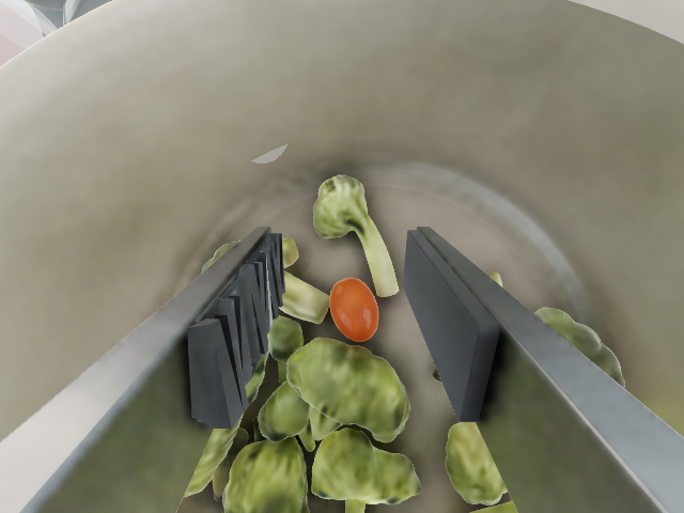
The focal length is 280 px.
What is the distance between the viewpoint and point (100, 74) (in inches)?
2.87

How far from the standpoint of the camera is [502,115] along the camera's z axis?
97 mm

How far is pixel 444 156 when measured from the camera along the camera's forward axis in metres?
0.139

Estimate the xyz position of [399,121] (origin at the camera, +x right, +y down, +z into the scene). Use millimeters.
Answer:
(25, -58, 120)

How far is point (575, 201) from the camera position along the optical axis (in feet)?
0.355

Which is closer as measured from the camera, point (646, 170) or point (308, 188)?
point (646, 170)

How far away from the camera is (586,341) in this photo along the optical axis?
0.102 metres

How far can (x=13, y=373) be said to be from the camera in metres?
0.097

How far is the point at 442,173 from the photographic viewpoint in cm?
14.8

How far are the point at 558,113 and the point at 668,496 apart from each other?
0.100 meters

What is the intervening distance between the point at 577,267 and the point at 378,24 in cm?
13.4

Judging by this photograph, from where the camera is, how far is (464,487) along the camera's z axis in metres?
0.114

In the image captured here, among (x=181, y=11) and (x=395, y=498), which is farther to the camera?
(x=395, y=498)

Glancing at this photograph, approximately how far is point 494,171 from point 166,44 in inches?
5.09

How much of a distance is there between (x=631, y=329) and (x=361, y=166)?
0.471ft

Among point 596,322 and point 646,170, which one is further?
point 596,322

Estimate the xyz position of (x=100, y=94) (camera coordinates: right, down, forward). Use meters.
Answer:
(-0.061, -0.042, 0.077)

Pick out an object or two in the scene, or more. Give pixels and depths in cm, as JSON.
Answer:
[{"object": "orange cherry tomato", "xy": [351, 297], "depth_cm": 13.0}, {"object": "broccoli floret", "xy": [331, 210], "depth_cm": 13.5}]
